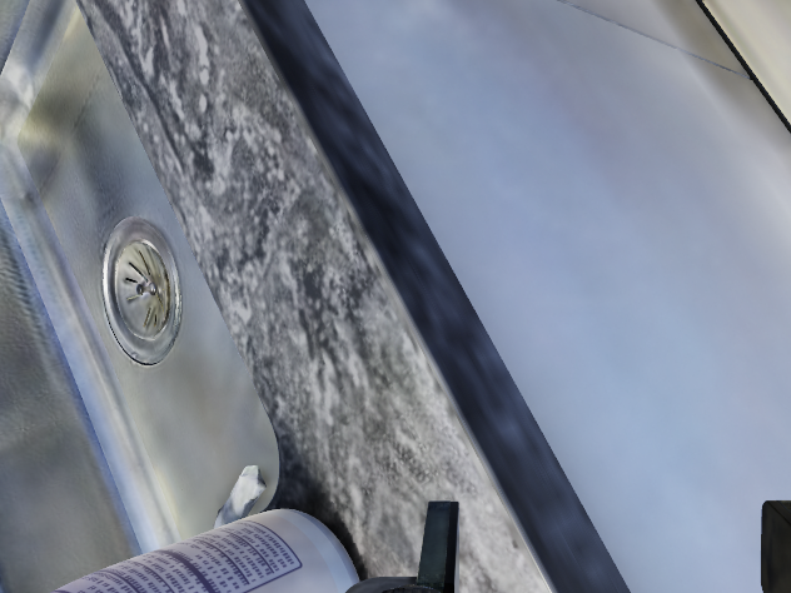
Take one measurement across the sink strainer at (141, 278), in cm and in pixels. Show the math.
Actual size ~ 8.2 cm
Edge pixels: (138, 241), (146, 338)
Apparent size = sqrt((146 - 138)**2 + (338 - 241)**2) = 97 px
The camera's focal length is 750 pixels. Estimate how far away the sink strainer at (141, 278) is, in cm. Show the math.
Distance from the camera = focal length * actual size / apparent size = 750 * 8.2 / 97 = 63.4 cm
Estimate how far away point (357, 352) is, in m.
0.269
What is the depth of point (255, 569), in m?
0.252
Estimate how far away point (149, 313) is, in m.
0.649
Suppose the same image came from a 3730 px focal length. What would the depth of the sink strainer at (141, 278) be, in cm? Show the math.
Distance from the camera = focal length * actual size / apparent size = 3730 * 8.2 / 97 = 315.3 cm
